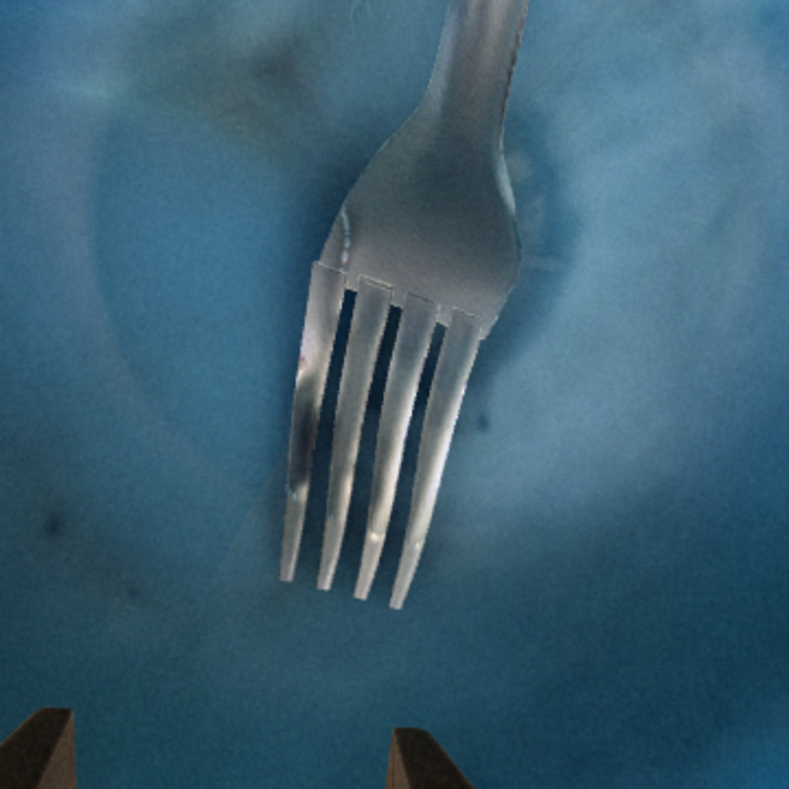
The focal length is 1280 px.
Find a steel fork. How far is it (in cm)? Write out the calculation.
Position in the image: (430, 220)
Edge pixels: (320, 260), (495, 321)
Size in the image = sqrt((495 - 320)^2 + (321 - 260)^2) = 185 px
Physical size: about 2.4 cm
Distance = focal length * physical size / size in the image = 1280 * 2.4 / 185 = 16.6 cm
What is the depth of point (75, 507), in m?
0.177
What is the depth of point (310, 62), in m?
0.168
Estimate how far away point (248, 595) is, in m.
0.183
